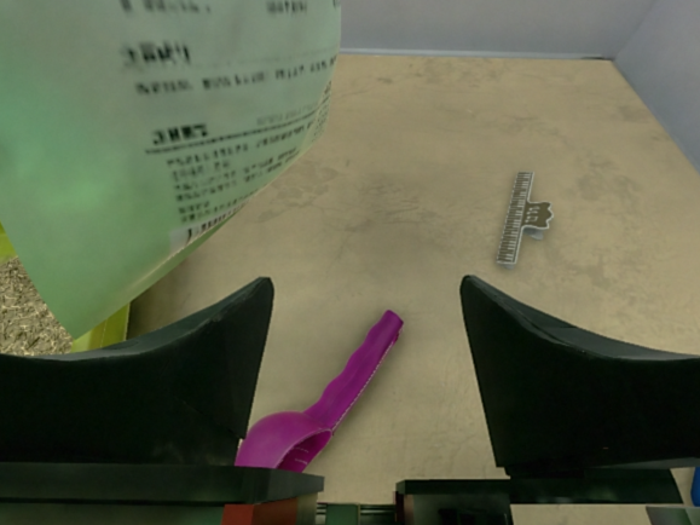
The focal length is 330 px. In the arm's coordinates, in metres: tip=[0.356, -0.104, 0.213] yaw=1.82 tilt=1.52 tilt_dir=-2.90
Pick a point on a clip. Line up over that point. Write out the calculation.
Clip: pixel (524, 223)
Spot straight below the gripper: (354, 357)
Error right in the picture ~ 0.185 m
Error up in the picture ~ 0.160 m
Picture right, in the arm's axes = (cos(yaw), sin(yaw)) = (cos(1.82), sin(1.82)) = (-0.247, 0.969)
Picture up, in the arm's axes = (-sin(yaw), cos(yaw)) = (-0.969, -0.247)
Move = error right * picture right + error up * picture up = 0.185 * (-0.247, 0.969) + 0.160 * (-0.969, -0.247) = (-0.201, 0.140) m
Target = tip + move = (0.356, -0.104) + (-0.201, 0.140) = (0.155, 0.036) m
Length of the move = sqrt((-0.201)**2 + 0.140**2) = 0.245 m
Lined up before moving (within 0.02 m)? 0.245 >= 0.02, so no
